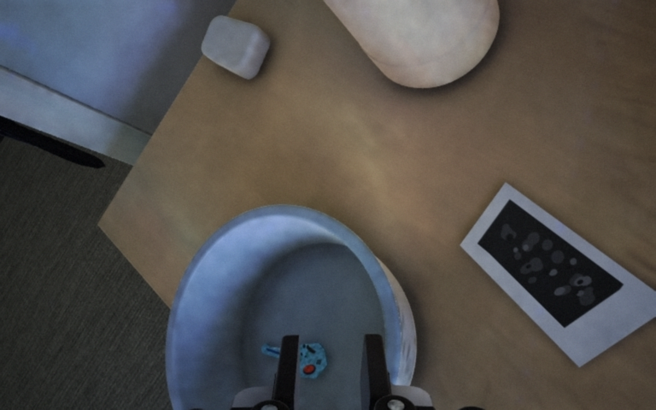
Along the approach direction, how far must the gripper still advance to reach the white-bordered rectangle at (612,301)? about 3.6 in
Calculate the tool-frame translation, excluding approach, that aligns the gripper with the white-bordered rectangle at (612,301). right: 6.1 in, then down: 1.0 in
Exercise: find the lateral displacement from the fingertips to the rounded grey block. left: 3.1 in
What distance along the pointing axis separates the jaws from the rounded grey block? about 11.4 in
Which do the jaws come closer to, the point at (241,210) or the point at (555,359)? the point at (555,359)
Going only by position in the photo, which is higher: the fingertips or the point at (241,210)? the point at (241,210)
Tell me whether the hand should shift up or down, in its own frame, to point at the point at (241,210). down
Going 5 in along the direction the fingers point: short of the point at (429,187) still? yes
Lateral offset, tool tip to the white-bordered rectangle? right: 6.1 in
